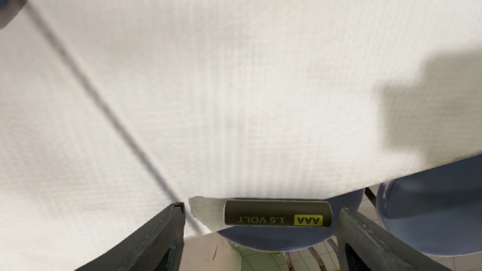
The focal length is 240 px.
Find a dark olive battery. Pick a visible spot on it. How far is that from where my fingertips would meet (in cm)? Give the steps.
Where the fingertips would meet: at (259, 216), depth ~ 9.8 cm
Dark olive battery: at (287, 216), depth ~ 9.4 cm
Forward = object depth - fingertip depth = 9.4 - 9.8 = -0.4 cm
Right of the fingertips ~ 1.1 cm
Down from the fingertips ~ -0.1 cm
Distance = sqrt(forward**2 + right**2 + down**2) = sqrt((-0.4)**2 + 1.1**2 + (-0.1)**2) = 1.2 cm
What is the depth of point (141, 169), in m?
0.099
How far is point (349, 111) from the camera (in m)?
0.083
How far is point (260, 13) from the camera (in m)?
0.070
